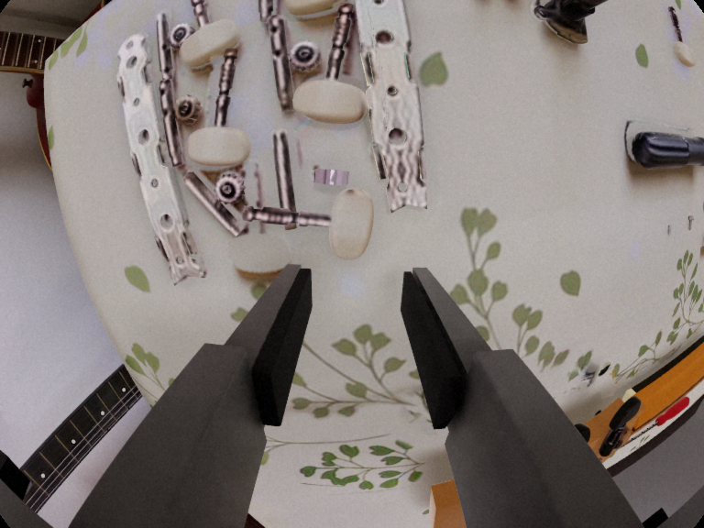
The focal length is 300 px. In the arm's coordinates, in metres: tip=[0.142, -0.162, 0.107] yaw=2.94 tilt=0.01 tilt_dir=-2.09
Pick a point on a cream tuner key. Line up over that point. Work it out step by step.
Cream tuner key: at (352, 240)
Going straight down, the gripper lands at: (355, 262)
Error right in the picture ≈ -0.002 m
Error up in the picture ≈ 0.010 m
Picture right, in the arm's axes = (cos(yaw), sin(yaw)) = (cos(2.94), sin(2.94)) = (-0.980, 0.200)
Picture up, in the arm's axes = (-sin(yaw), cos(yaw)) = (-0.200, -0.980)
Move = error right × picture right + error up × picture up = -0.002 × (-0.980, 0.200) + 0.010 × (-0.200, -0.980) = (0.000, -0.010) m
Goal = tip + move = (0.142, -0.162) + (0.000, -0.010) = (0.142, -0.172) m
Length of the move = √(0.000² + (-0.010)²) = 0.010 m
Lined up already (within 0.02 m)? 0.010 < 0.02, so yes
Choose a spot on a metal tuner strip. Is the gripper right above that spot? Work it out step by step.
Metal tuner strip: at (406, 108)
Going straight down, the gripper lands at: (355, 262)
Error right in the picture ≈ 0.014 m
Error up in the picture ≈ 0.054 m
Picture right, in the arm's axes = (cos(yaw), sin(yaw)) = (cos(2.94), sin(2.94)) = (-0.980, 0.200)
Picture up, in the arm's axes = (-sin(yaw), cos(yaw)) = (-0.200, -0.980)
Move = error right × picture right + error up × picture up = 0.014 × (-0.980, 0.200) + 0.054 × (-0.200, -0.980) = (-0.025, -0.050) m
Goal = tip + move = (0.142, -0.162) + (-0.025, -0.050) = (0.117, -0.212) m
Length of the move = √((-0.025)² + (-0.050)²) = 0.056 m
Lined up (within 0.02 m)? 0.056 ≥ 0.02, so no
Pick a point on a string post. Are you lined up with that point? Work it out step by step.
String post: at (283, 165)
Going straight down, the gripper lands at: (355, 262)
Error right in the picture ≈ -0.024 m
Error up in the picture ≈ 0.034 m
Picture right, in the arm's axes = (cos(yaw), sin(yaw)) = (cos(2.94), sin(2.94)) = (-0.980, 0.200)
Picture up, in the arm's axes = (-sin(yaw), cos(yaw)) = (-0.200, -0.980)
Move = error right × picture right + error up × picture up = -0.024 × (-0.980, 0.200) + 0.034 × (-0.200, -0.980) = (0.017, -0.038) m
Goal = tip + move = (0.142, -0.162) + (0.017, -0.038) = (0.159, -0.200) m
Length of the move = √(0.017² + (-0.038)²) = 0.042 m
Lined up (within 0.02 m)? 0.042 ≥ 0.02, so no
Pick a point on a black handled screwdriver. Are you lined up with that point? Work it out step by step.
Black handled screwdriver: at (645, 148)
Going straight down, the gripper lands at: (355, 262)
Error right in the picture ≈ 0.122 m
Error up in the picture ≈ 0.060 m
Picture right, in the arm's axes = (cos(yaw), sin(yaw)) = (cos(2.94), sin(2.94)) = (-0.980, 0.200)
Picture up, in the arm's axes = (-sin(yaw), cos(yaw)) = (-0.200, -0.980)
Move = error right × picture right + error up × picture up = 0.122 × (-0.980, 0.200) + 0.060 × (-0.200, -0.980) = (-0.132, -0.034) m
Goal = tip + move = (0.142, -0.162) + (-0.132, -0.034) = (0.010, -0.196) m
Length of the move = √((-0.132)² + (-0.034)²) = 0.136 m
Lined up (within 0.02 m)? 0.136 ≥ 0.02, so no
